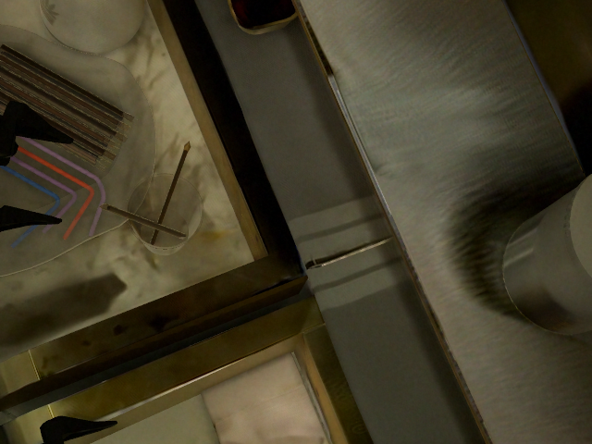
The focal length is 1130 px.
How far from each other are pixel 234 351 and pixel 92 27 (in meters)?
0.464

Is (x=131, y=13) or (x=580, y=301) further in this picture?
(x=131, y=13)

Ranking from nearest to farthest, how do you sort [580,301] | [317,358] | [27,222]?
1. [580,301]
2. [27,222]
3. [317,358]

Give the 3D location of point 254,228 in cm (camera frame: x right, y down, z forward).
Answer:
(-5.1, 0.7, 140.6)

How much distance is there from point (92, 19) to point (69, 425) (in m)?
0.538

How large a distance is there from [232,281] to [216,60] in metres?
0.286

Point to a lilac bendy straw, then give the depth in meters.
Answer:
(69, 191), 1.488 meters

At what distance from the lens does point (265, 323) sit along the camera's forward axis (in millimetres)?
1369

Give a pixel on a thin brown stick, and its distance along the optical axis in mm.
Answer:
(154,224), 1419 mm

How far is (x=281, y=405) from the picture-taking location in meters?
1.445

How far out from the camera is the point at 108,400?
1.326 m

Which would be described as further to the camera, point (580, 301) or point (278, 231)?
point (278, 231)

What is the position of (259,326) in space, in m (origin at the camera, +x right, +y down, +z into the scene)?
(-0.044, 0.127, 1.367)

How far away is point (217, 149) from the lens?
4.777 feet

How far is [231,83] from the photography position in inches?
56.45

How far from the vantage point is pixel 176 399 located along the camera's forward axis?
1.405m

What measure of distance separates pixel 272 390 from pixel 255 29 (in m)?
0.457

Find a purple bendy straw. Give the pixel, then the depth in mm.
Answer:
[48, 150], 1498 mm

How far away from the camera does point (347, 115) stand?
100.2cm

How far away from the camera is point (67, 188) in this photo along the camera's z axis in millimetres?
1489
